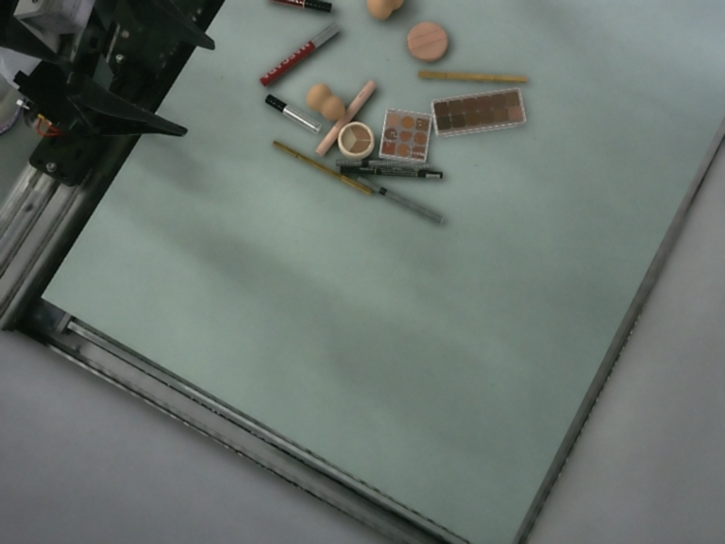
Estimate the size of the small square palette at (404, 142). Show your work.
Actual size ≈ 7.2 cm
Edges: (402, 160), (409, 110)
Size in pixels = √((409 - 402)² + (160 - 110)²) = 50 px
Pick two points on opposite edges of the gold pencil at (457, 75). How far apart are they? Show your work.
Actual size ≈ 10.8 cm
Edges: (418, 73), (494, 78)
Size in pixels = √((494 - 418)² + (78 - 73)²) = 76 px
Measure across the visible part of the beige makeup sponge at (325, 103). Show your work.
Actual size ≈ 5.7 cm
Edges: (310, 88), (340, 118)
Size in pixels = √((340 - 310)² + (118 - 88)²) = 42 px
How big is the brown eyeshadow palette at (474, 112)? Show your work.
Actual size ≈ 12.8 cm
Edges: (433, 118), (523, 105)
Size in pixels = √((523 - 433)² + (118 - 105)²) = 91 px
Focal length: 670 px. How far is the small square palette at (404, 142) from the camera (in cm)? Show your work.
Depth = focal length × actual size / size in pixels = 670 × 7.2 / 50 = 96.5 cm
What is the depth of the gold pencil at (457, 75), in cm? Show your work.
Depth = focal length × actual size / size in pixels = 670 × 10.8 / 76 = 95.2 cm
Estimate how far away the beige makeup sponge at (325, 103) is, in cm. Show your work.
Depth = focal length × actual size / size in pixels = 670 × 5.7 / 42 = 90.9 cm
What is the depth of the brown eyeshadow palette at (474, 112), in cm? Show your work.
Depth = focal length × actual size / size in pixels = 670 × 12.8 / 91 = 94.2 cm
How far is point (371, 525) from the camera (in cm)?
92.2
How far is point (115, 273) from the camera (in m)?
0.910
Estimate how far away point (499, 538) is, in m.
0.866
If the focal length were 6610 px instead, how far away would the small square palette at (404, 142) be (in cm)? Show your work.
Depth = focal length × actual size / size in pixels = 6610 × 7.2 / 50 = 951.8 cm
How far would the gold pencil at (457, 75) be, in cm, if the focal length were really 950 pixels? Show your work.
Depth = focal length × actual size / size in pixels = 950 × 10.8 / 76 = 135.0 cm
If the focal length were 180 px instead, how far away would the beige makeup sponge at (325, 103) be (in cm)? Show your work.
Depth = focal length × actual size / size in pixels = 180 × 5.7 / 42 = 24.4 cm
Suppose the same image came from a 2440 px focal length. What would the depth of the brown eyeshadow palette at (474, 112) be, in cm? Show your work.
Depth = focal length × actual size / size in pixels = 2440 × 12.8 / 91 = 343.2 cm
